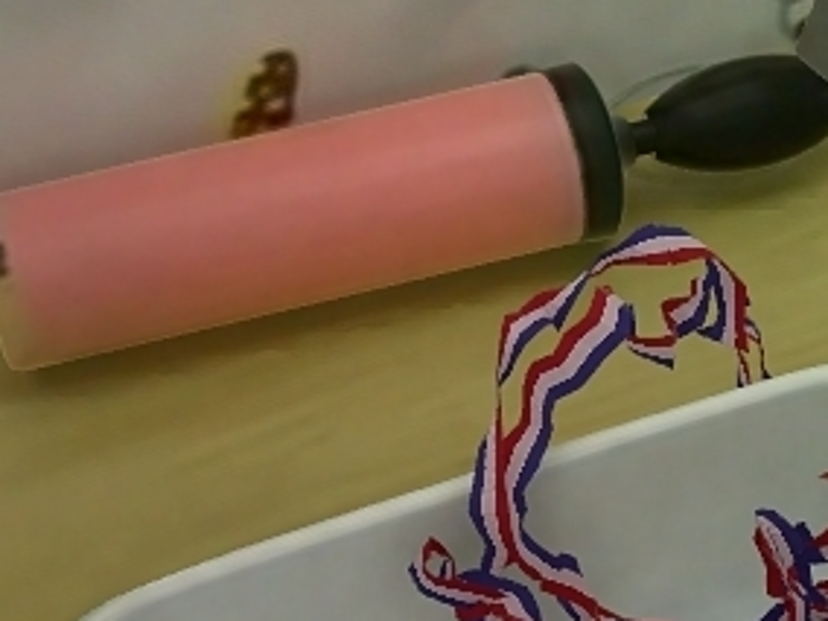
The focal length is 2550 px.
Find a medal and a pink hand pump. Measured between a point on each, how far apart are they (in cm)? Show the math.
Medal: at (502, 599), depth ≈ 57.4 cm
Pink hand pump: at (144, 243), depth ≈ 68.0 cm
Gap across the image ≈ 11.4 cm
Depth gap = 68.0 − 57.4 = 10.6 cm
Total distance = √(gap across the image² + depth gap²) = √(11.4² + 10.6²) = 15.6 cm
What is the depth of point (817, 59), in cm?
38.2
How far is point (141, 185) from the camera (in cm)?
68.8
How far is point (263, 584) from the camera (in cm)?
57.6
